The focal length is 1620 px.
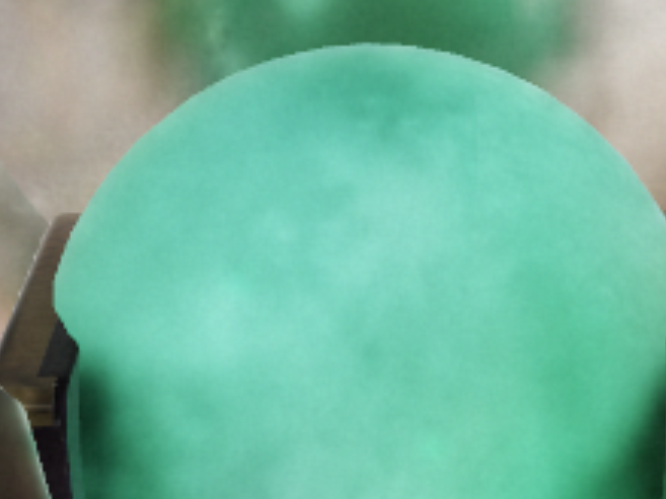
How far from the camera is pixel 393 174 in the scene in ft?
0.41

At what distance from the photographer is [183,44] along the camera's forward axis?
7.14 inches

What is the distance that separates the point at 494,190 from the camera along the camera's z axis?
0.12 meters

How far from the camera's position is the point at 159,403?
0.12 m

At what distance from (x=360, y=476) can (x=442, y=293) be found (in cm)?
1.5

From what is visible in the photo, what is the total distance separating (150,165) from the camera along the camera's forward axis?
0.439ft

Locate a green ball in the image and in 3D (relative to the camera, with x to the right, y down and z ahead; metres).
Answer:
(485, 482), at (0.011, 0.017, 0.121)

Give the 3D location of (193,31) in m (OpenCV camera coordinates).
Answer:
(-0.016, -0.024, 0.181)

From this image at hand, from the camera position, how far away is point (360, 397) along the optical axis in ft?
0.39

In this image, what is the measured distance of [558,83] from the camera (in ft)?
0.60

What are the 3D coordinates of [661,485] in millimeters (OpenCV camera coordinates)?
(27, 19, 132)

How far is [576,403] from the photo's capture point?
0.405ft

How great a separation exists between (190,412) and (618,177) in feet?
0.13
